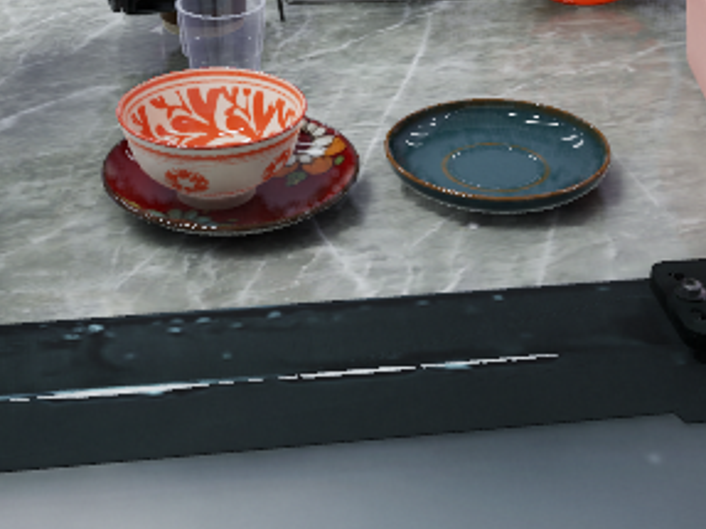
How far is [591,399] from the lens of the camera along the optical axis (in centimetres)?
71.2

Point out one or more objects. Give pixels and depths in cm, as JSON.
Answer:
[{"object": "blue grey plate", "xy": [537, 158], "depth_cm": 92.5}]

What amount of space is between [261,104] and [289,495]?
1.058 ft

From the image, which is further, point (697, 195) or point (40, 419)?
point (697, 195)

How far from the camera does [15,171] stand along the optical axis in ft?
3.038

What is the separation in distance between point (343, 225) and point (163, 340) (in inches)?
6.24

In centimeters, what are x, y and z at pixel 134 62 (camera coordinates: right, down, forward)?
(-16.6, -15.3, 107.7)

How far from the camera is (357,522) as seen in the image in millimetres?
637

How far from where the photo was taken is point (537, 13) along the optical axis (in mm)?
1159

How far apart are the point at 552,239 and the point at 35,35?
1.600 ft

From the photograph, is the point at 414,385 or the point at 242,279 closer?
the point at 414,385

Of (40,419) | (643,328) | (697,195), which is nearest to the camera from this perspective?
(40,419)

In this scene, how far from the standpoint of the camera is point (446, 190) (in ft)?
2.810

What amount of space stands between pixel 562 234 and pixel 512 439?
203 millimetres

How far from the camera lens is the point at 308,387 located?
2.356ft

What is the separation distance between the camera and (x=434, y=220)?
2.861 ft

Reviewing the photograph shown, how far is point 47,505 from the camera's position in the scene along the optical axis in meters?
0.644

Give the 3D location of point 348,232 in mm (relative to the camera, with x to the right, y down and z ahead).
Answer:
(-3, -19, 859)
